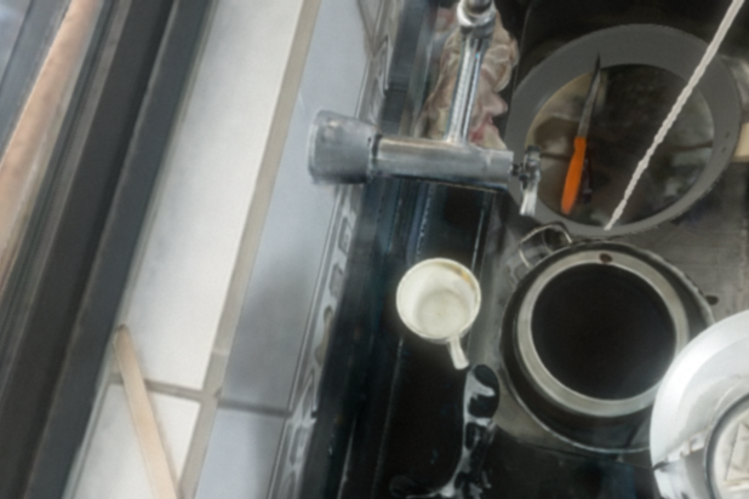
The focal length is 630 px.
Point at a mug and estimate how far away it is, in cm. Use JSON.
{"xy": [436, 313], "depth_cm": 61.9}
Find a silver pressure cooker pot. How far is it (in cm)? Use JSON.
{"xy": [570, 323], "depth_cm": 65.3}
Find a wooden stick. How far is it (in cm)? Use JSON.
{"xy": [167, 497], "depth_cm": 32.4}
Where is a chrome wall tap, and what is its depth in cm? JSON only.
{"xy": [358, 161], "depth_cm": 40.9}
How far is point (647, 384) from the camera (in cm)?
62.8
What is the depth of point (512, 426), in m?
0.74
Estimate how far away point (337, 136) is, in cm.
40.7
